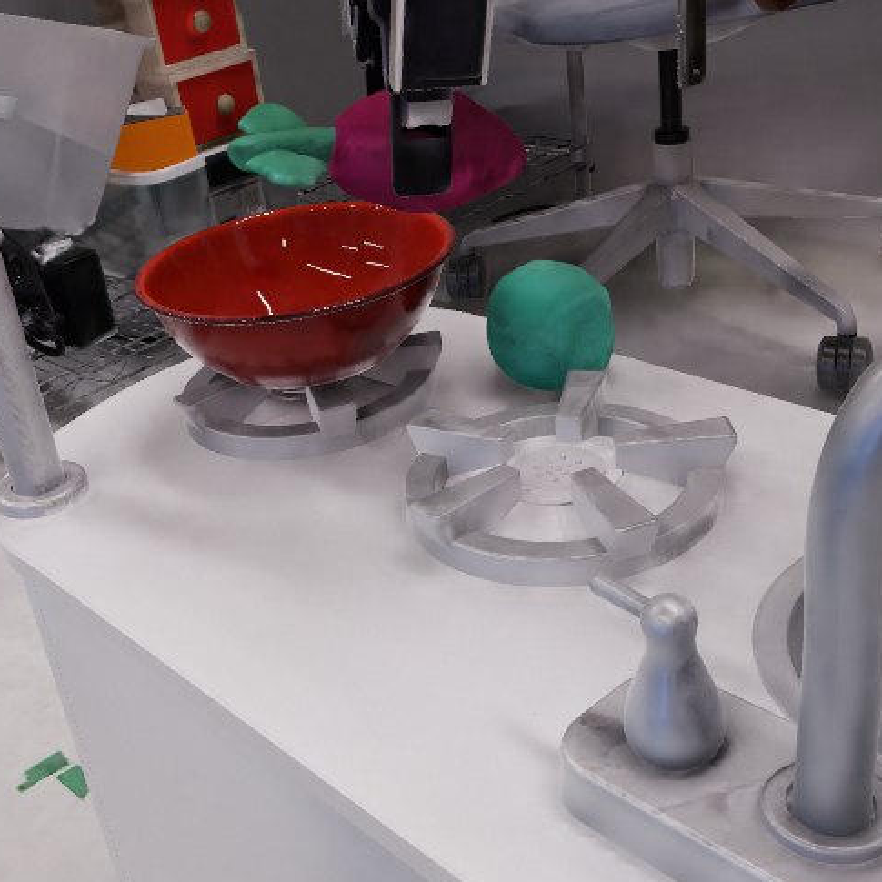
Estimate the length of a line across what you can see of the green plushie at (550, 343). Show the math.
Real span ≈ 6.4 cm
Opposite edges: (550, 260), (550, 390)
Span in the image = 390 - 260 = 130 px
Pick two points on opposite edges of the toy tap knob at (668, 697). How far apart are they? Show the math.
Real span ≈ 5.0 cm
Opposite edges: (644, 596), (685, 768)
Span in the image = √((685 - 644)² + (768 - 596)²) = 177 px
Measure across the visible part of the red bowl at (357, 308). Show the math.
Real span ≈ 13.1 cm
Opposite edges: (160, 320), (439, 273)
Span in the image = √((439 - 160)² + (320 - 273)²) = 283 px
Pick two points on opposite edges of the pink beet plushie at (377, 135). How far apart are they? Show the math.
Real span ≈ 4.3 cm
Opposite edges: (377, 91), (377, 205)
Span in the image = 205 - 91 = 114 px
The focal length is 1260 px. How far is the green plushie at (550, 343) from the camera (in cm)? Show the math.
Depth = focal length × real span / span in the image = 1260 × 6.4 / 130 = 62.0 cm
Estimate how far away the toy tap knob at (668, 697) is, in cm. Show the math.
Depth = focal length × real span / span in the image = 1260 × 5.0 / 177 = 35.6 cm
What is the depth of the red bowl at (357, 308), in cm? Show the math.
Depth = focal length × real span / span in the image = 1260 × 13.1 / 283 = 58.3 cm
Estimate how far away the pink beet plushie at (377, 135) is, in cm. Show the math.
Depth = focal length × real span / span in the image = 1260 × 4.3 / 114 = 47.5 cm
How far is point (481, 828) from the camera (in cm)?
37.6
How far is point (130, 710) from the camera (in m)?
0.542
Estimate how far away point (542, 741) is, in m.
0.404
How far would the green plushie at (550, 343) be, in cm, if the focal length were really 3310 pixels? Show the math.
Depth = focal length × real span / span in the image = 3310 × 6.4 / 130 = 163.0 cm
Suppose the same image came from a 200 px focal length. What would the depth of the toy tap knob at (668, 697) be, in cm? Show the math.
Depth = focal length × real span / span in the image = 200 × 5.0 / 177 = 5.6 cm
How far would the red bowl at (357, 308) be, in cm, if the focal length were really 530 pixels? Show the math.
Depth = focal length × real span / span in the image = 530 × 13.1 / 283 = 24.5 cm
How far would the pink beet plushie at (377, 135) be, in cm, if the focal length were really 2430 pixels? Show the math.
Depth = focal length × real span / span in the image = 2430 × 4.3 / 114 = 91.7 cm
